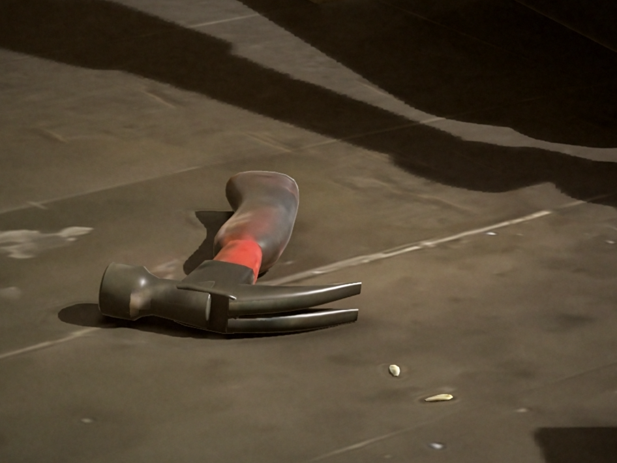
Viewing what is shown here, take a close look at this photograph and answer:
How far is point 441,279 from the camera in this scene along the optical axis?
1.379 m

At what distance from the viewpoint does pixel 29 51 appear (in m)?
1.720

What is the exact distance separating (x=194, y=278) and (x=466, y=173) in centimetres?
29.4

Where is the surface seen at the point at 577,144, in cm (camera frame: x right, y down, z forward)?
(17.4, -5.6, 159.7)

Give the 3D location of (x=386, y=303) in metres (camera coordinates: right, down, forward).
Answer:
(0.043, 0.039, 1.345)

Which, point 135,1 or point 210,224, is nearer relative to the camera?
point 210,224

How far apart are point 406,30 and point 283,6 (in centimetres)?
10.2

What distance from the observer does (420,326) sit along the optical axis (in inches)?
51.94

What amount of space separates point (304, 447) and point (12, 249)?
28.2cm

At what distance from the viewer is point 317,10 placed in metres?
1.845

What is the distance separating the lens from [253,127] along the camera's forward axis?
159.8 centimetres

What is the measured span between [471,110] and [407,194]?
0.170 metres

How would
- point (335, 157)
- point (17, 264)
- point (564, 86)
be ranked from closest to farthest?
1. point (17, 264)
2. point (335, 157)
3. point (564, 86)

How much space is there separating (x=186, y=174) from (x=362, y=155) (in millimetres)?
119

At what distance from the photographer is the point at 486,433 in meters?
1.205

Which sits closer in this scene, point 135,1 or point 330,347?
point 330,347

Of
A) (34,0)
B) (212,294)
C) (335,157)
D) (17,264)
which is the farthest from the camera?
(34,0)

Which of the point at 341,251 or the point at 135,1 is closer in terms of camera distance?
the point at 341,251

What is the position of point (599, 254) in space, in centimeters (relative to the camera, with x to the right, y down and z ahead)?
(16.8, 1.3, 142.6)

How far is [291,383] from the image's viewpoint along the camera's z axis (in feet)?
4.090

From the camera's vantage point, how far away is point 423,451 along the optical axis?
3.883 ft

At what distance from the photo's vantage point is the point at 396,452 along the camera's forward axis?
118.1 cm

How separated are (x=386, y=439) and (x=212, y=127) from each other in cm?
44.5
